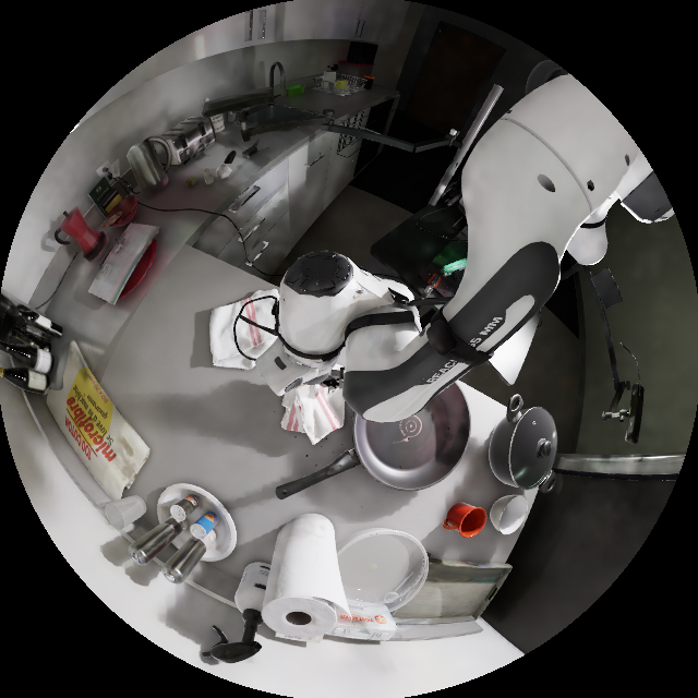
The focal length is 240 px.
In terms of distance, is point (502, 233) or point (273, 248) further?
point (273, 248)

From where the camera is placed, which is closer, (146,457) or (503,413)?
(146,457)

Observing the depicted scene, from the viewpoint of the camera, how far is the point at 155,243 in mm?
568

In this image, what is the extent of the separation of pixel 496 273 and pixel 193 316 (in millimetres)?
671

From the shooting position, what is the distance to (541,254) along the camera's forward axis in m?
0.11

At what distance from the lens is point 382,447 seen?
0.55 m

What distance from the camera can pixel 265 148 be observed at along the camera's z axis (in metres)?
0.78

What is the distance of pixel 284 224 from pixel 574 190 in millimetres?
1434

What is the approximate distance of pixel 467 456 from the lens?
58.6cm

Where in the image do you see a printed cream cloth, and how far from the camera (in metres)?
(108, 450), 0.399 metres

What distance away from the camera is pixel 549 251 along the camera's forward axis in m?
0.11

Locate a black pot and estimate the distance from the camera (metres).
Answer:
(495, 455), 0.550 metres

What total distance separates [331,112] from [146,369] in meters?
0.86

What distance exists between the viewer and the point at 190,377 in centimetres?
52.1

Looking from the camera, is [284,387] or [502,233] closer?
[502,233]

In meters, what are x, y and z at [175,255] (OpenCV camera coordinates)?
(-0.551, -0.295, 0.594)

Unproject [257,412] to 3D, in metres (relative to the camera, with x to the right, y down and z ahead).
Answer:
(-0.214, 0.150, 0.532)

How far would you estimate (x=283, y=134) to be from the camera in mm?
837

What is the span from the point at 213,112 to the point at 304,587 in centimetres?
94.0

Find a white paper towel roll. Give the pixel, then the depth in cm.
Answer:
(307,578), 25.6 cm
